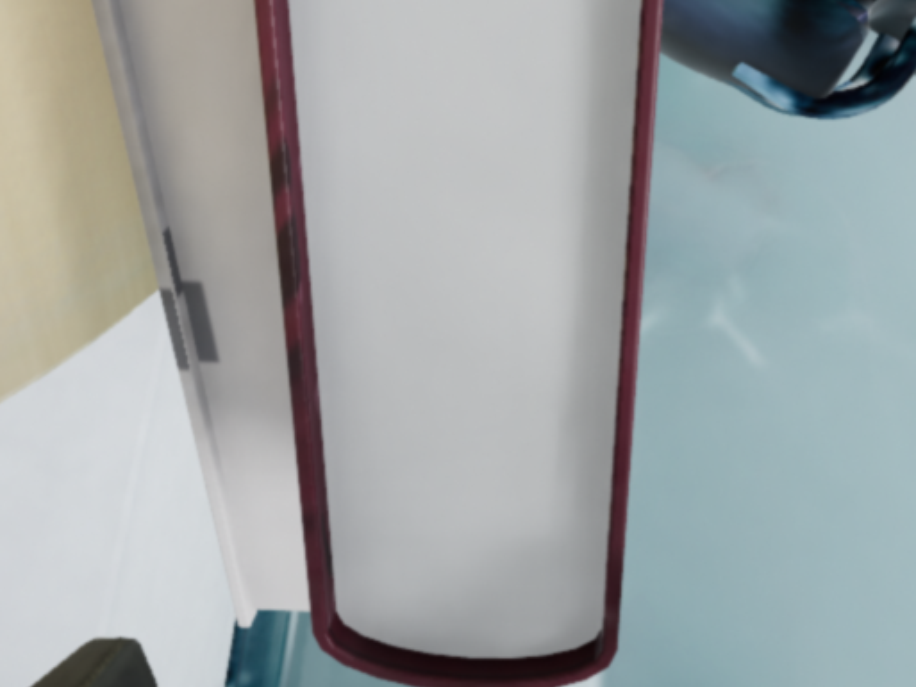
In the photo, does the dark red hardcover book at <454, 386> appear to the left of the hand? yes
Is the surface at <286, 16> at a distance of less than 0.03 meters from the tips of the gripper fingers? no
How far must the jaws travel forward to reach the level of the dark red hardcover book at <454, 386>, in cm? 3.1 centimeters more.
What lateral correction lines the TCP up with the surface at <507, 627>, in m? It's 0.011 meters left.
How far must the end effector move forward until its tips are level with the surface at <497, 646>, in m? 0.023 meters ahead.
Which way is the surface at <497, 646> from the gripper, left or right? Going by the photo, left.
